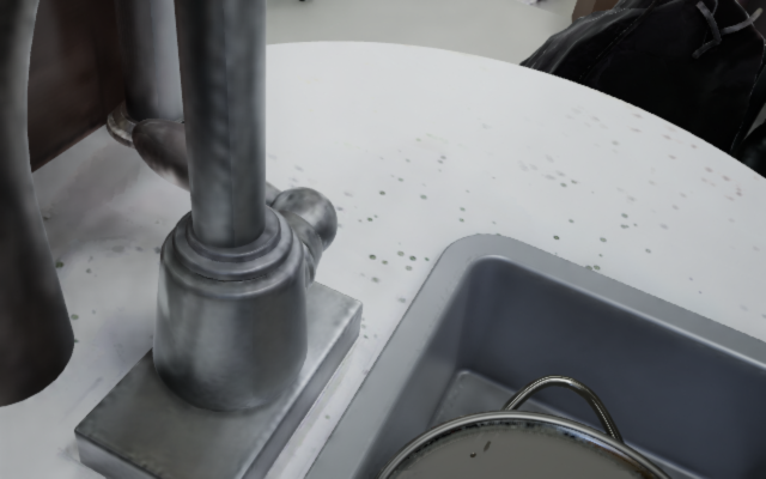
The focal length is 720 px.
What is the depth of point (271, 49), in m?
0.42
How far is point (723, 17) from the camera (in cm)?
100.9
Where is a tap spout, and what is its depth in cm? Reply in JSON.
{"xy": [216, 83], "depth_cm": 15.5}
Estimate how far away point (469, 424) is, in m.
0.26
